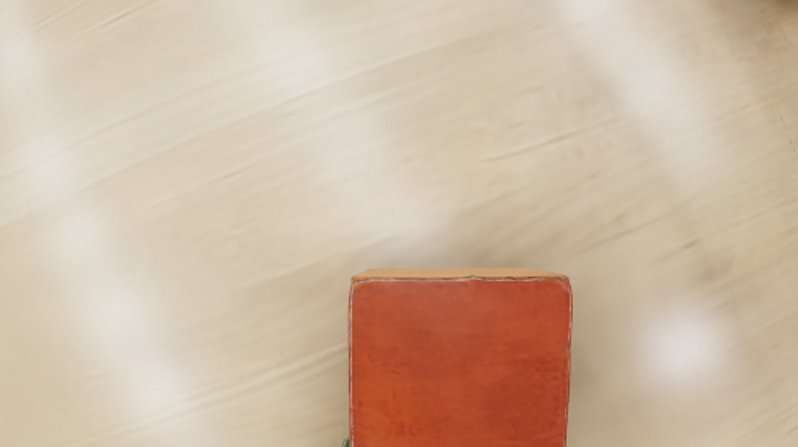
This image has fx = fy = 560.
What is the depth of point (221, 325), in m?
0.167
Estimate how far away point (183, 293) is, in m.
0.168
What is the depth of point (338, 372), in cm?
16.7
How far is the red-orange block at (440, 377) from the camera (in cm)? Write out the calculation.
Real size ≈ 5.0 cm
Edges: (348, 377), (569, 377)
Apparent size = 569 − 348 = 221 px
Distance from the camera = focal length × real size / apparent size = 560 × 5.0 / 221 = 12.7 cm
